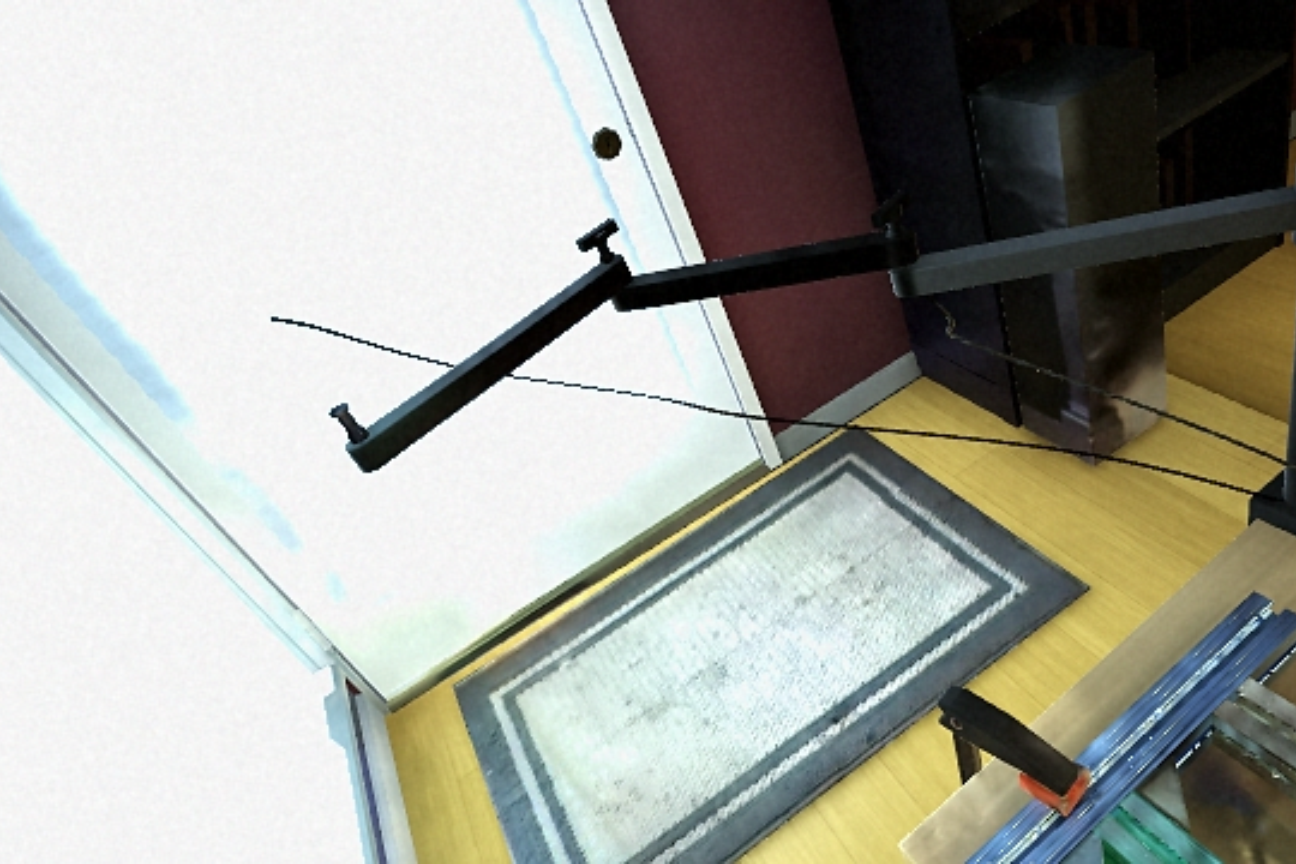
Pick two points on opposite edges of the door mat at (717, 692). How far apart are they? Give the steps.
True span ≈ 114.4 cm
Endpoints: (502, 832), (990, 516)
Span in the image = sqrt((990 - 502)^2 + (832 - 516)^2) = 581 px
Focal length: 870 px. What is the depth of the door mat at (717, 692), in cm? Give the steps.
Distance from the camera = focal length * true span / span in the image = 870 * 114.4 / 581 = 171.3 cm
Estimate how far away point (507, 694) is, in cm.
188.3
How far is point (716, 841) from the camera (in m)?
1.480
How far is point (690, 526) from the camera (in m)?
2.131
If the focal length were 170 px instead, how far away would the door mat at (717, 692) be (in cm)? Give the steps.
Distance from the camera = focal length * true span / span in the image = 170 * 114.4 / 581 = 33.5 cm
